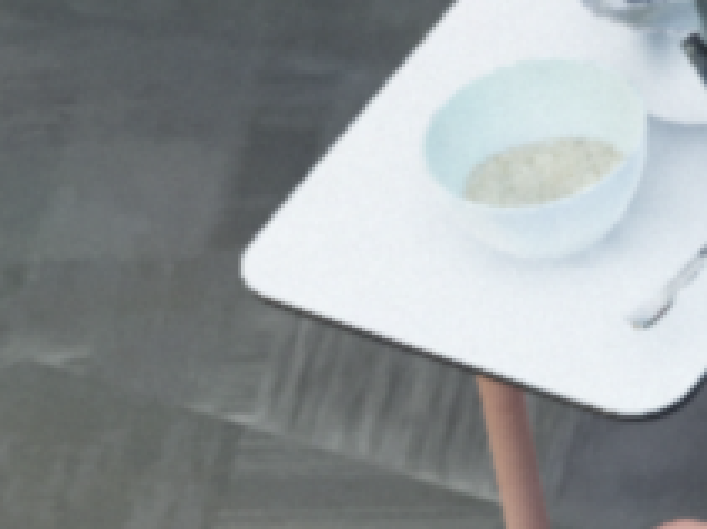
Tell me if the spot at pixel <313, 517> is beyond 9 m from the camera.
No
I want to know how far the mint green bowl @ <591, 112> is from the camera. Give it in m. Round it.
Approximately 3.7 m
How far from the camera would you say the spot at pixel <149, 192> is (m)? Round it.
Approximately 4.8 m
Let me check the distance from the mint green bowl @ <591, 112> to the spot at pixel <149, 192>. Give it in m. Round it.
Approximately 1.1 m
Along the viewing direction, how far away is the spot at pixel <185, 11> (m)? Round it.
Approximately 5.0 m
